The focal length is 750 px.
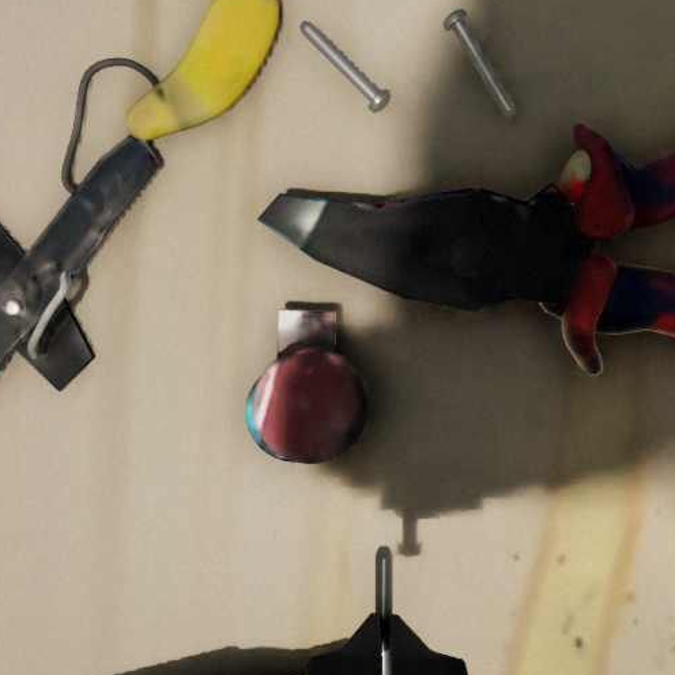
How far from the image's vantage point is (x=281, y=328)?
20.1cm

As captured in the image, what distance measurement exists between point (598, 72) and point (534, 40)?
20 millimetres

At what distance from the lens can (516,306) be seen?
206mm

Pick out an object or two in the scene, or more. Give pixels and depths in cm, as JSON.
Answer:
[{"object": "silver screw", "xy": [494, 87], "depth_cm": 19.8}]

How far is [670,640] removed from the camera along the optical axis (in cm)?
21.0

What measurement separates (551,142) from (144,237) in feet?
0.38

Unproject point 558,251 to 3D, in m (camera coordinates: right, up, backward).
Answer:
(0.056, 0.022, -0.185)

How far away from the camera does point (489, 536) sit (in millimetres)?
210

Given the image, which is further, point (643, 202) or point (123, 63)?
point (123, 63)

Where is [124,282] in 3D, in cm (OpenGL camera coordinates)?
(-5.9, 1.5, -21.1)

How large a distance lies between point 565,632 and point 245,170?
0.516 feet

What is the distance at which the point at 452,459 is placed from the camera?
0.21 m

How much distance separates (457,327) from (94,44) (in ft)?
0.42

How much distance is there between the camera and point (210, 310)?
21.0 cm

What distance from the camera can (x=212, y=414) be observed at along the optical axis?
0.696ft

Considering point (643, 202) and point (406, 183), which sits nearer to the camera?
point (643, 202)

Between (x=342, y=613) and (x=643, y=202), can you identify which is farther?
(x=342, y=613)

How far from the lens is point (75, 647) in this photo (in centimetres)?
21.8
